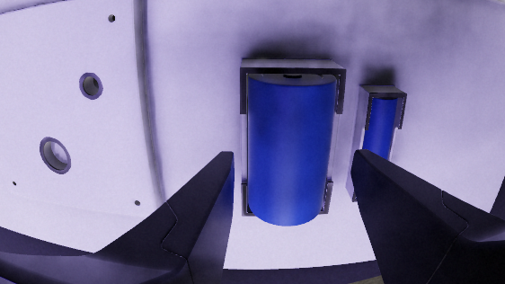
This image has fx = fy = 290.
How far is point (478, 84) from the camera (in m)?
0.124
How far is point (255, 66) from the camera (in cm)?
10.5
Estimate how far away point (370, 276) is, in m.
0.172
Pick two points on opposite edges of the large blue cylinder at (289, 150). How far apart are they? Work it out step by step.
Actual size ≈ 3.1 cm
Edge pixels: (248, 150), (329, 150)
Size in the image = 329 - 248 = 81 px
